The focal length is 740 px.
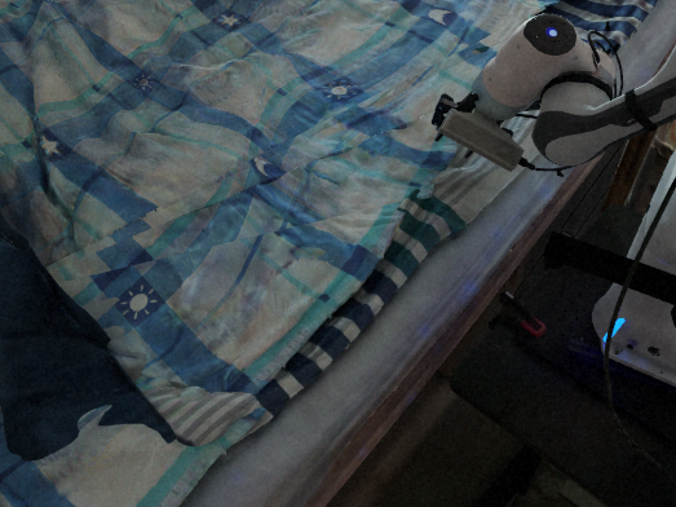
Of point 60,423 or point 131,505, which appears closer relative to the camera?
point 131,505

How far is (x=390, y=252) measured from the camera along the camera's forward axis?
4.028 ft

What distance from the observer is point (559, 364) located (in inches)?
53.13

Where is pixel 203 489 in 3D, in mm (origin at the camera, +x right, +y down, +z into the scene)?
(-185, 324, 1001)

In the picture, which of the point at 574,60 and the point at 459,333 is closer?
the point at 574,60

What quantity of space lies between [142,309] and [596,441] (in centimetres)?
79.5

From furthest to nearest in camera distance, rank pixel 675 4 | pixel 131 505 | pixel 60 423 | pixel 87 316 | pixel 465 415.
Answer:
pixel 465 415 > pixel 675 4 > pixel 87 316 > pixel 60 423 > pixel 131 505

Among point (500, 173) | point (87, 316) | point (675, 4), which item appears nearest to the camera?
point (87, 316)

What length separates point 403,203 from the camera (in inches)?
50.58

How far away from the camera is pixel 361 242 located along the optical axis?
1.231m

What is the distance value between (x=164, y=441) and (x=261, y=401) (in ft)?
0.476

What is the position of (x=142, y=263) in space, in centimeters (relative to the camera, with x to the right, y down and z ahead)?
(-32.8, 1.6, 123.2)

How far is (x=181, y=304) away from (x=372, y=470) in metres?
1.193

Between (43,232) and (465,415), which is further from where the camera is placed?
(465,415)

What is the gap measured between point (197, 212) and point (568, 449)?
0.761 m

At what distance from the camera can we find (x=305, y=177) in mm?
1338

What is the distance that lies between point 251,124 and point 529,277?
937 mm

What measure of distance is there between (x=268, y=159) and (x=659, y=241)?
2.284 feet

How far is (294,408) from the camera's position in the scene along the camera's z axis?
1.081 m

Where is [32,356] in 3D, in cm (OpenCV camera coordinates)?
(-45.4, 15.3, 108.4)

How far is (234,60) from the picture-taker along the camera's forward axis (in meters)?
1.594

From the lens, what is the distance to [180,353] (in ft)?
3.631

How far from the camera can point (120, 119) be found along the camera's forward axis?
145.6 centimetres
